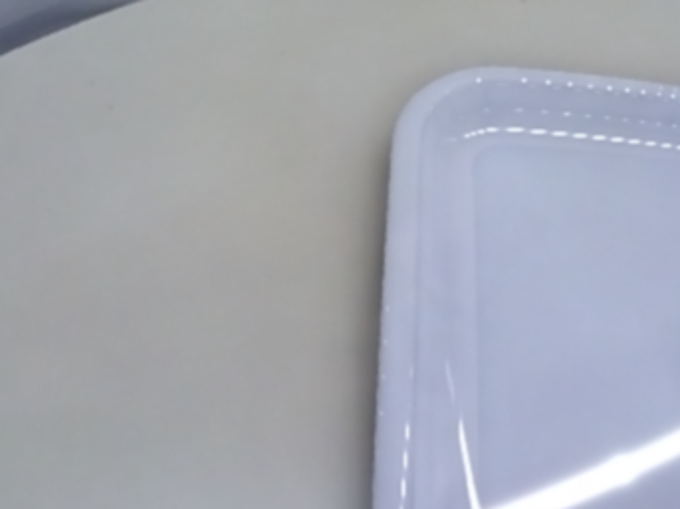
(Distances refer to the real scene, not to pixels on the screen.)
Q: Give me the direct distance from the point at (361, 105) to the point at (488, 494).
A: ~12 centimetres
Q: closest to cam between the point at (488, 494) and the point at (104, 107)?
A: The point at (488, 494)
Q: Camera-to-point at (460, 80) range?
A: ~15 centimetres
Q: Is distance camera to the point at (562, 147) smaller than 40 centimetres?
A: Yes
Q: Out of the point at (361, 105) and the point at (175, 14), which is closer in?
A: The point at (361, 105)
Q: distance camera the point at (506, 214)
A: ~14 centimetres
